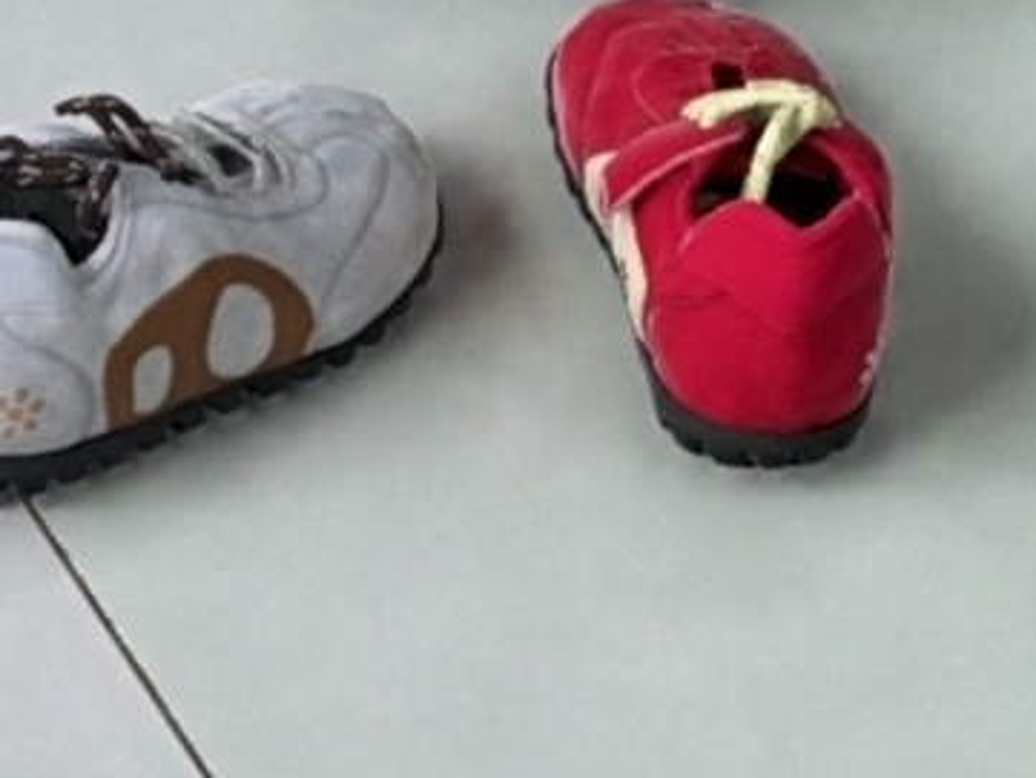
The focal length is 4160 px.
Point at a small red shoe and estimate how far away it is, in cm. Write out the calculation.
Location: (718, 259)
Endpoints: (614, 270), (888, 163)
Span in pixels = √((888 − 614)² + (270 − 163)²) = 294 px
True span ≈ 7.3 cm
Depth = focal length × true span / span in pixels = 4160 × 7.3 / 294 = 103.3 cm
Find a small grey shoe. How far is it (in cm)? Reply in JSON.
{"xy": [142, 219], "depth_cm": 94.3}
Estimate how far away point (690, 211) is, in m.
1.001
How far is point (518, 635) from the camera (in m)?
0.948
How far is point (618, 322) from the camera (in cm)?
104.6
